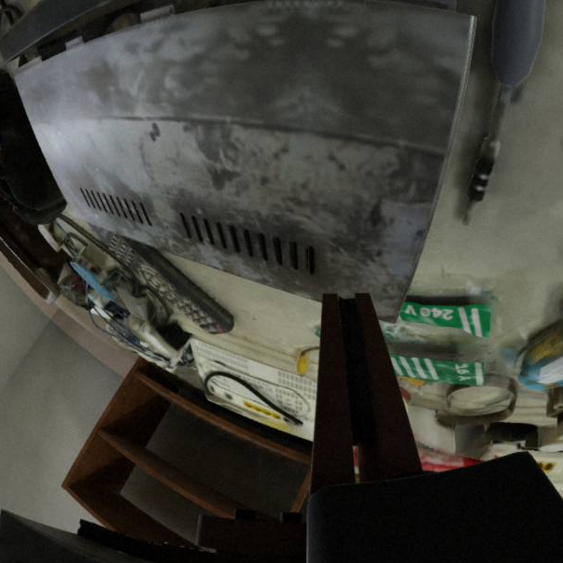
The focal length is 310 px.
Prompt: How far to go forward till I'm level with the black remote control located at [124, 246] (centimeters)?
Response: 14.2 centimeters

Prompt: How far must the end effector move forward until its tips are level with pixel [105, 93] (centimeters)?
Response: 5.9 centimeters

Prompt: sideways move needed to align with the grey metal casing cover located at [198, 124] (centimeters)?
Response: Left 4.9 centimeters

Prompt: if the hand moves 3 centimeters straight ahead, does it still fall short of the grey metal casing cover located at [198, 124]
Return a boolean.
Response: True

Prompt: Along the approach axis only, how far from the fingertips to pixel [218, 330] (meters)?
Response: 0.132 meters

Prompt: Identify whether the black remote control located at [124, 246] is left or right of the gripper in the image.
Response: Left

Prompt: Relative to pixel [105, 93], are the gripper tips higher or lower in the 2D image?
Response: Lower

